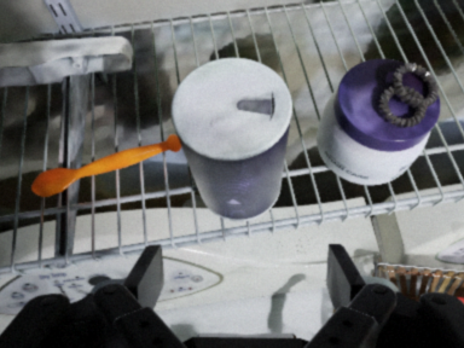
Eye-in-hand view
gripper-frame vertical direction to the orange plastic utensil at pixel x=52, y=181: Down.
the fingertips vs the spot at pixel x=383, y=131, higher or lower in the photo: Lower.
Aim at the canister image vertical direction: Up.
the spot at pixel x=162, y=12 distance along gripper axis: 14.6 inches.
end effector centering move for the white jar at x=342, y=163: 3.7 inches right and 0.2 inches up.
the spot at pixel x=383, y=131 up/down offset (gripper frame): 1.6 inches up.
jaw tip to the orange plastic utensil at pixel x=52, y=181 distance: 10.8 inches.
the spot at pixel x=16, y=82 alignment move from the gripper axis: 10.7 inches left and 3.1 inches up.
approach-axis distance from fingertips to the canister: 3.1 inches.
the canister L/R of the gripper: Left.
